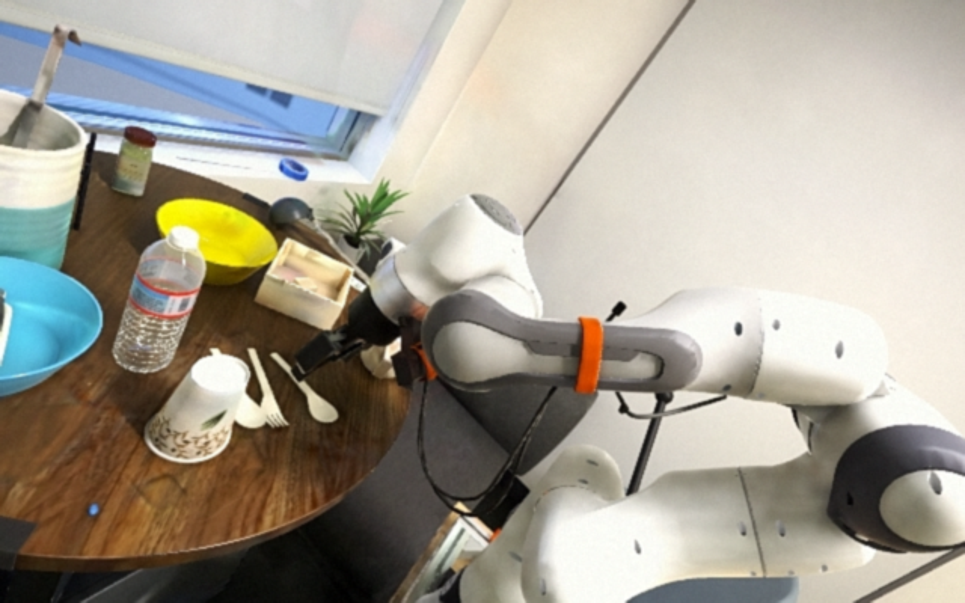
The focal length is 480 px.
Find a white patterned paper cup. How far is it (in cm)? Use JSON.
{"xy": [216, 400], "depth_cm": 49.1}
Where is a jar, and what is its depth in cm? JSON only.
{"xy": [130, 174], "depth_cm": 78.8}
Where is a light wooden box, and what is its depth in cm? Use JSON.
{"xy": [324, 318], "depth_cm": 81.0}
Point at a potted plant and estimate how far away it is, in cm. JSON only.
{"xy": [380, 201], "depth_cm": 178.1}
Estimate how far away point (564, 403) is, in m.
1.784
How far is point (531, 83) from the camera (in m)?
1.855
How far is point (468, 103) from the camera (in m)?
1.989
